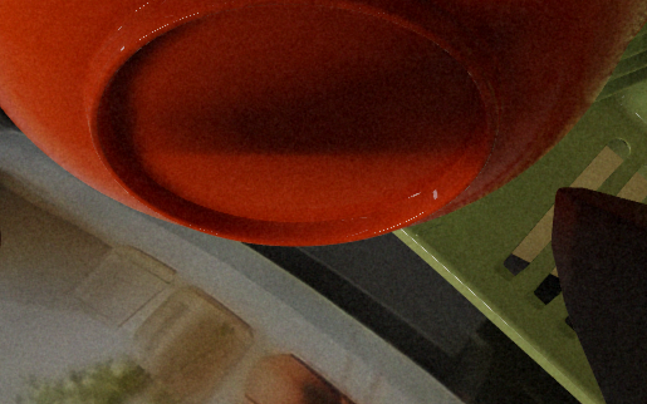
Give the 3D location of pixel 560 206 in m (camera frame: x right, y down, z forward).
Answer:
(0.036, 0.001, 0.169)

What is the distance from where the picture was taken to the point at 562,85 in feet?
0.623

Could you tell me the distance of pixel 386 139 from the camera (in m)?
0.193

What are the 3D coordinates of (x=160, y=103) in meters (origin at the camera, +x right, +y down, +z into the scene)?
(-0.027, -0.016, 0.185)

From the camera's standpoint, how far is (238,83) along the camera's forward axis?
18.1 cm

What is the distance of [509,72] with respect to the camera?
18.2cm

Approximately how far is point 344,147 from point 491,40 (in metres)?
0.034

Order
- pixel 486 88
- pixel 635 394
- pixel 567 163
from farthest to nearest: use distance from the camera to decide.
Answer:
pixel 567 163 > pixel 486 88 > pixel 635 394

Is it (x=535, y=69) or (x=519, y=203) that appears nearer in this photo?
(x=535, y=69)

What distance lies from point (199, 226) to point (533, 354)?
0.354 m

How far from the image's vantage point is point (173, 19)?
6.46 inches

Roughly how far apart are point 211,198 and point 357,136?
33mm

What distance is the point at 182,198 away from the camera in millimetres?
209

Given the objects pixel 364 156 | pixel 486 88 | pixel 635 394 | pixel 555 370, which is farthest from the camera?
pixel 555 370

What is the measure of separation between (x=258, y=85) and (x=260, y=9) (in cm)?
1.7

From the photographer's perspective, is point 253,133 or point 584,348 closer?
point 584,348

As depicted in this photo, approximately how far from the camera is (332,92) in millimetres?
183

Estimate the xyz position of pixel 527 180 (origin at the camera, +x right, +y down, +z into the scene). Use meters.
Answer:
(0.102, -0.011, 0.563)

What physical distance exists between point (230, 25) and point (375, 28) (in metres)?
0.022

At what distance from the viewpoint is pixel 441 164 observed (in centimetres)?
20.0

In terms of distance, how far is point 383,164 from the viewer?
0.654ft

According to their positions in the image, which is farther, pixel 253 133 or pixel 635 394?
pixel 253 133
